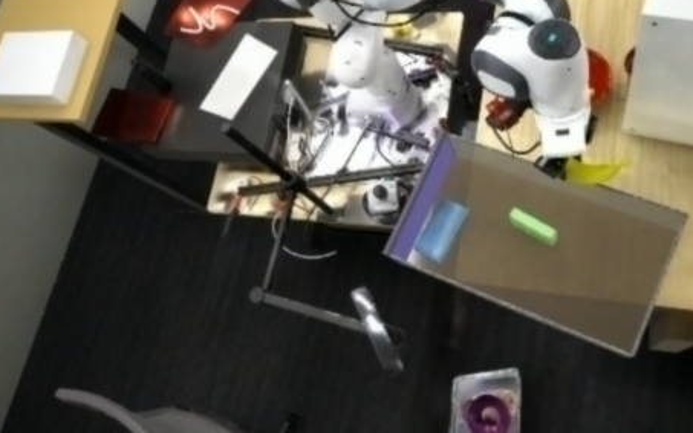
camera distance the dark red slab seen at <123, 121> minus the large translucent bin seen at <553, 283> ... 0.69 meters
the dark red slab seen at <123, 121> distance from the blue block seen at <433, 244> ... 1.11 meters
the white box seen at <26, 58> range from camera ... 1.68 meters
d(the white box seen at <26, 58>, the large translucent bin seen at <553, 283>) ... 1.52 meters
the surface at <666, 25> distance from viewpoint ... 0.81 meters
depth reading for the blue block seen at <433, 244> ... 1.23 meters
